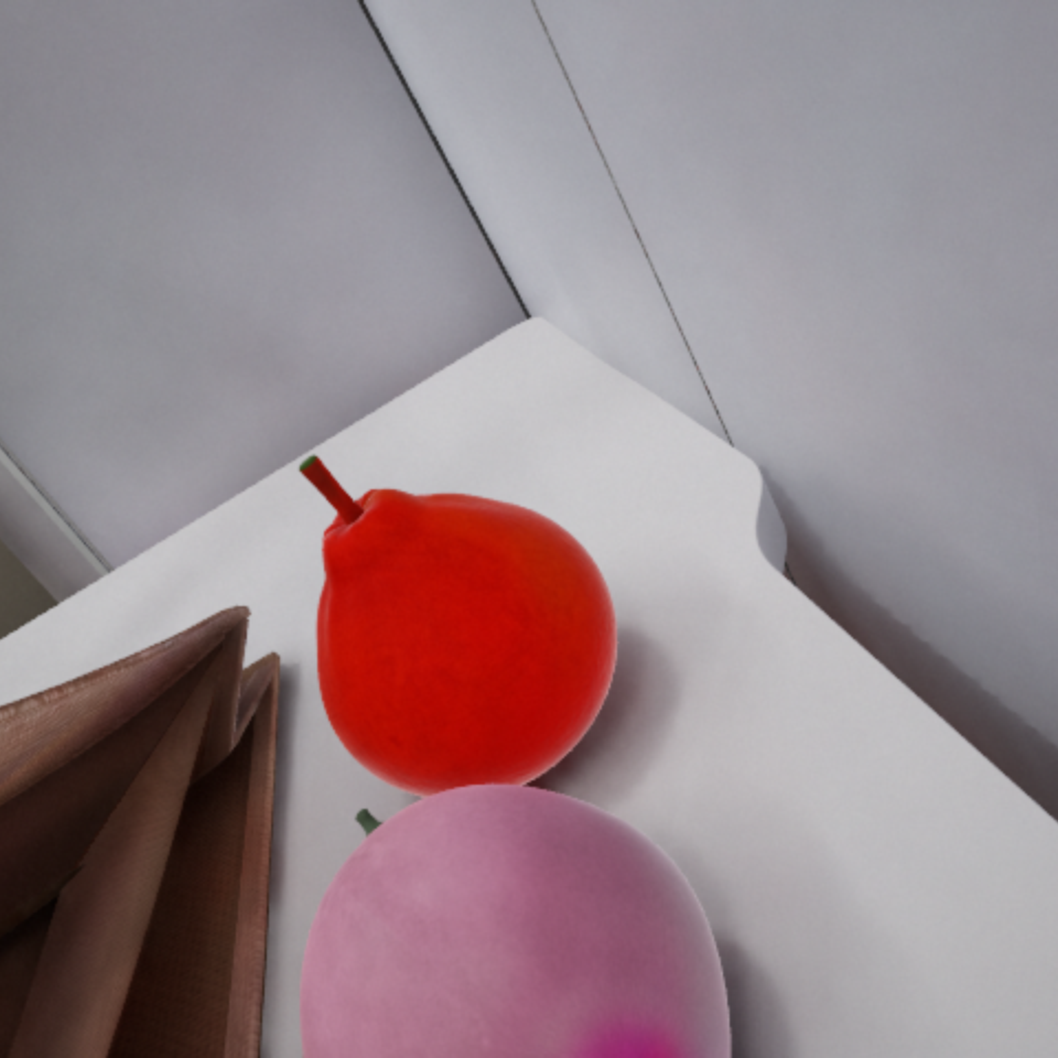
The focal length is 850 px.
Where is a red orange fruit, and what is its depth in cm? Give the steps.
Pixel: (419, 602)
Edge pixels: (315, 630), (612, 605)
Size in pixels = sqrt((612 - 315)^2 + (630 - 605)^2) = 298 px
True size: about 7.7 cm
Depth = focal length * true size / size in pixels = 850 * 7.7 / 298 = 22.0 cm
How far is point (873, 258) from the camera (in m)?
0.159
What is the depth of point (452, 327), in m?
0.706
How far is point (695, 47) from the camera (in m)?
0.180
